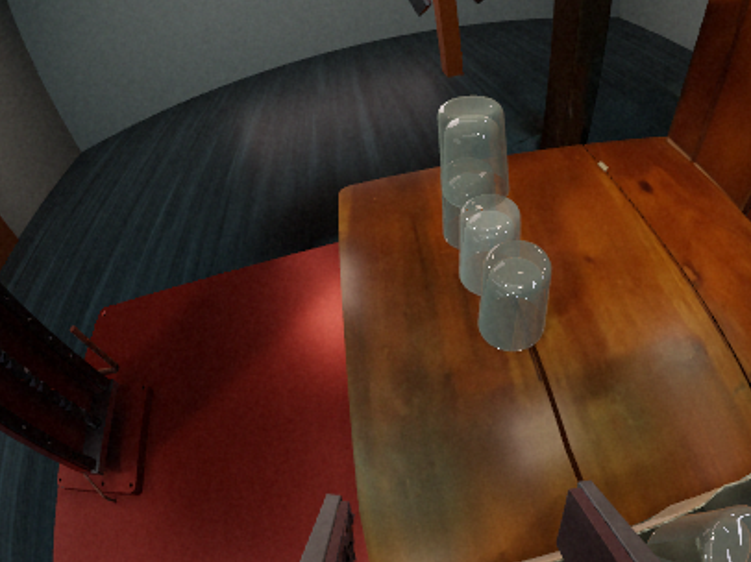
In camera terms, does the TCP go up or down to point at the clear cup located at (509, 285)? Head up to aim at the clear cup located at (509, 285).
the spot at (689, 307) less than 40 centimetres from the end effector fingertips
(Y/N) Y
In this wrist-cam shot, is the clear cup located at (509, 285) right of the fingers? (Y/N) Y
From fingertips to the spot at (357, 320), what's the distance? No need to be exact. I'd put it at 22 centimetres.
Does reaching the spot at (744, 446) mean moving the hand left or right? It's right for the spot at (744, 446).
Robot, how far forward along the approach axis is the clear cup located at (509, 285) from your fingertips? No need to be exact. Roughly 14 centimetres ahead of the tips.
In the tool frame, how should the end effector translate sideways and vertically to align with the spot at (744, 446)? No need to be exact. Aligning the claw with the spot at (744, 446) in the end effector's frame takes 21 centimetres to the right and 6 centimetres down.
